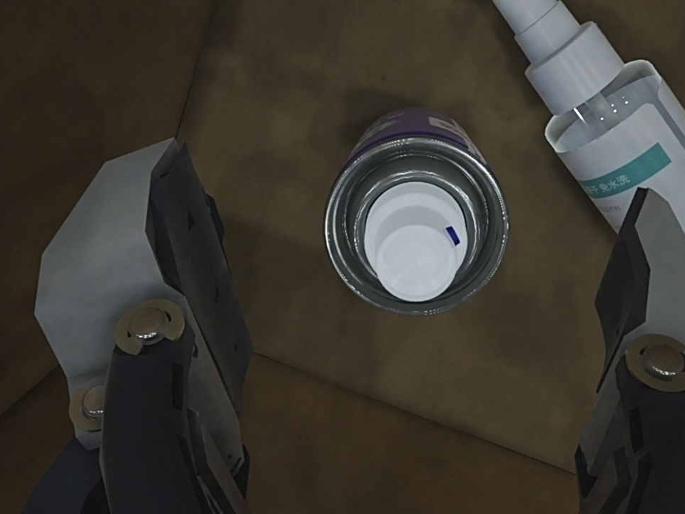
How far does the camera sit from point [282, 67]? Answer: 23.1cm
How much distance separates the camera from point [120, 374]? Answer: 7.7cm
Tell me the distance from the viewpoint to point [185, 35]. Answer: 21.2cm
